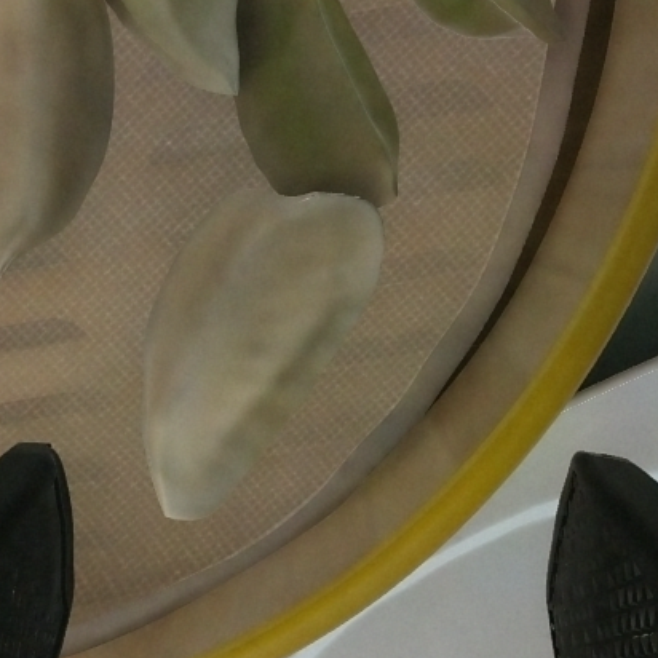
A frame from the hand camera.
* **the spot at [190, 277] camera range:** 16.1 centimetres
* **the spot at [364, 232] camera range:** 15.9 centimetres
* **the spot at [289, 601] camera range:** 15.6 centimetres
* **the cream dumpling near [289, 272] camera range:** 15.8 centimetres
* **the spot at [583, 636] camera range:** 10.9 centimetres
* **the spot at [63, 221] camera range:** 16.6 centimetres
